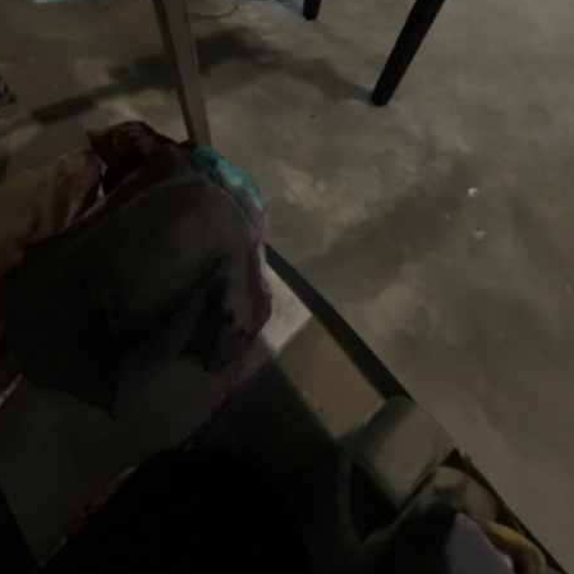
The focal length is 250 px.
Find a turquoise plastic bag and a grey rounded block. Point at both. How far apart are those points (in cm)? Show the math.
Turquoise plastic bag: pixel (224, 170), depth ≈ 43.4 cm
Grey rounded block: pixel (423, 442), depth ≈ 39.4 cm
Difference across the image ≈ 55.6 cm
Depth difference = 43.4 - 39.4 = 4.0 cm
Straight-line distance = √(difference across the image² + depth difference²) = √(55.6² + 4.0²) = 55.7 cm
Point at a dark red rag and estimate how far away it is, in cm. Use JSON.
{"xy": [139, 142], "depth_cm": 39.4}
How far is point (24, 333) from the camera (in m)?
0.30
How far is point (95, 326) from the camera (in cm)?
28.0
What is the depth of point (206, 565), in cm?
23.9
